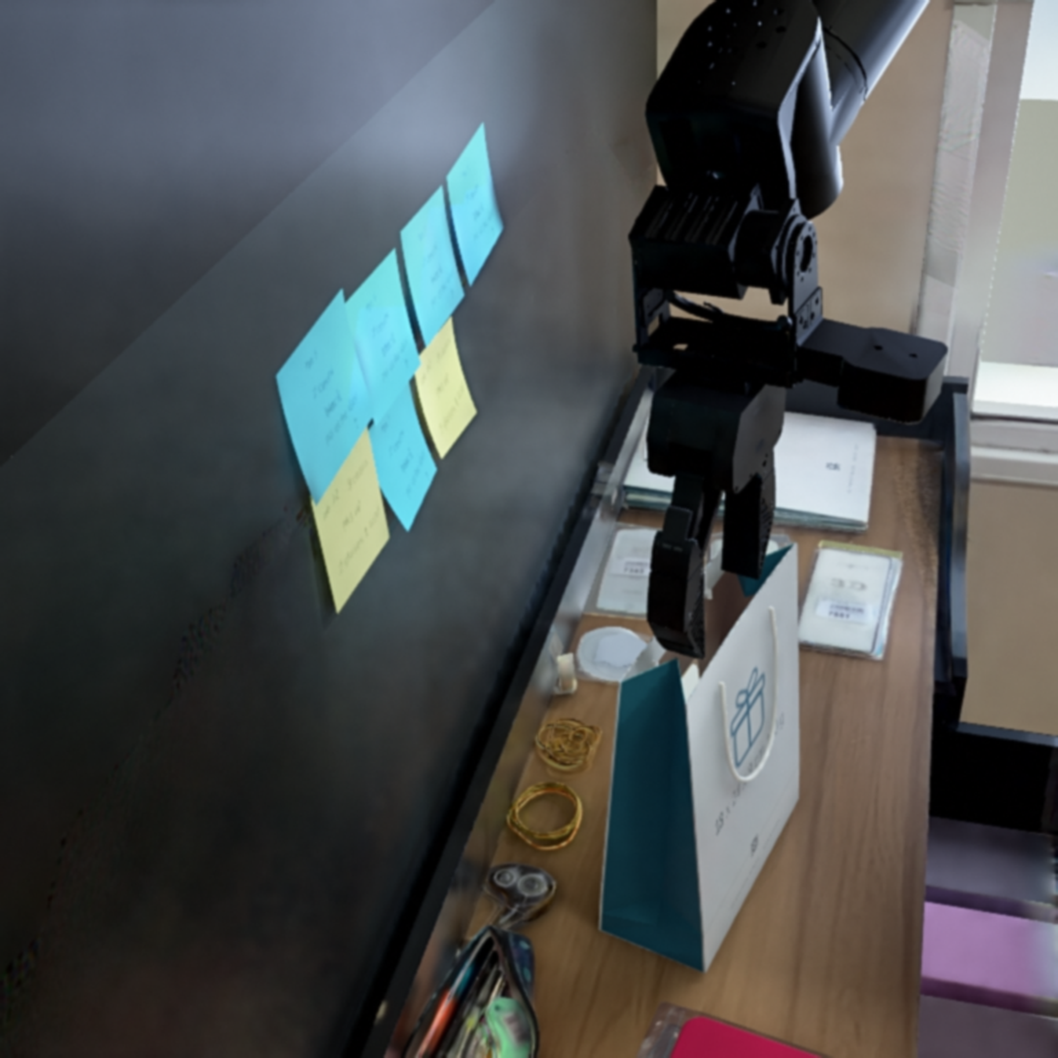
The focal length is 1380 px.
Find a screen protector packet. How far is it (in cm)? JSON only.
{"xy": [836, 604], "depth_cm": 126.4}
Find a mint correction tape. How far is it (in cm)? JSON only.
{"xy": [507, 1025], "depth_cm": 90.2}
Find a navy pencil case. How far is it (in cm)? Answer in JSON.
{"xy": [522, 962], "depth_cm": 93.8}
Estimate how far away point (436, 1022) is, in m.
0.906
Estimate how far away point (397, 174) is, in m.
0.792
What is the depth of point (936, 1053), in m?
1.030
